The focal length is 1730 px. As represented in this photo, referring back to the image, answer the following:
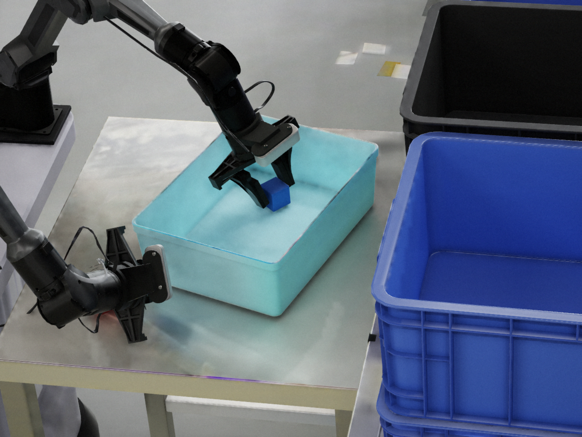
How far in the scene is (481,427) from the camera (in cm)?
189.9

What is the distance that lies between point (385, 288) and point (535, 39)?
1.925 feet

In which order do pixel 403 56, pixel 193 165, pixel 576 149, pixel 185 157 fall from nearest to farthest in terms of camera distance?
pixel 576 149, pixel 193 165, pixel 185 157, pixel 403 56

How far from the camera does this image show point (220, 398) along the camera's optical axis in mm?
2377

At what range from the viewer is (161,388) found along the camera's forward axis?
2388 millimetres

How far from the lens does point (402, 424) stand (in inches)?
75.28

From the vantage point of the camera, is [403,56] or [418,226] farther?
[403,56]

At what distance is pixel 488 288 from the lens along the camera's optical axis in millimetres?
2082

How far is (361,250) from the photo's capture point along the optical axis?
256.4 centimetres

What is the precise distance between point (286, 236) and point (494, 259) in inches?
20.98

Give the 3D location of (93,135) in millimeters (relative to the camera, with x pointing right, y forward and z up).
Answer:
(-492, 4309, 206)

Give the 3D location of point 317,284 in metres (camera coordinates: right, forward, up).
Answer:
(0.039, 2.506, -0.095)

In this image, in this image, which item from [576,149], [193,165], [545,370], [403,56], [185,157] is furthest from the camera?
[403,56]

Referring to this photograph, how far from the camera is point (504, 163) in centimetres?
205.7

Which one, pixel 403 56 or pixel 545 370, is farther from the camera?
pixel 403 56

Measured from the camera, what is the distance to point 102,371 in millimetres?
2389

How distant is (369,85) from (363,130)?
1617 mm

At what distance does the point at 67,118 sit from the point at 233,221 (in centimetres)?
47.4

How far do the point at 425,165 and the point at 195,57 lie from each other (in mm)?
553

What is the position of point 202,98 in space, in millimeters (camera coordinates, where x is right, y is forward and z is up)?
(-130, 2532, 176)

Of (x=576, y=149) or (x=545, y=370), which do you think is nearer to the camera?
(x=545, y=370)

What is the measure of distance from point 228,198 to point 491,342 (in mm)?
922

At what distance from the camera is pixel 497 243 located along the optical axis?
212.5 centimetres
